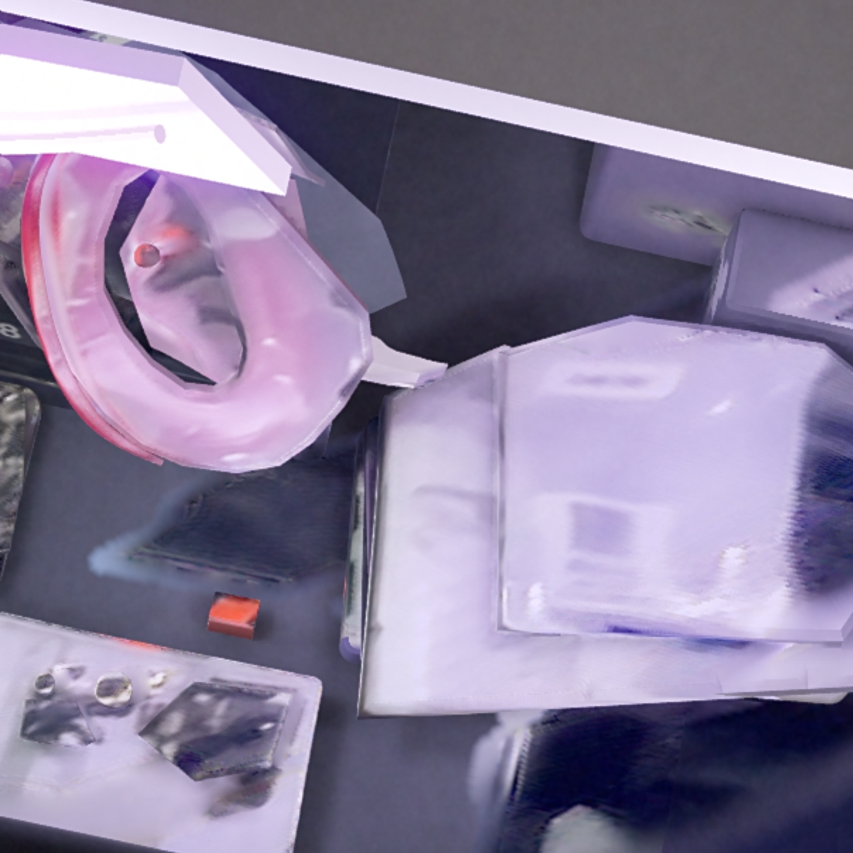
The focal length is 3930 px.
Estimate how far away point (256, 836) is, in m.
1.31
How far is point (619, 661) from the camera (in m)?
1.32
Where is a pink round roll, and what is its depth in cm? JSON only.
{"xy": [205, 246], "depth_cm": 123.5}
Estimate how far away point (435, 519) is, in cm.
132.3
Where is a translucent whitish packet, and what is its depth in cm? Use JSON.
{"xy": [744, 482], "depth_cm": 132.5}
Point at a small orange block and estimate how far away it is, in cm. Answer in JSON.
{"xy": [236, 613], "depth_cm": 134.4}
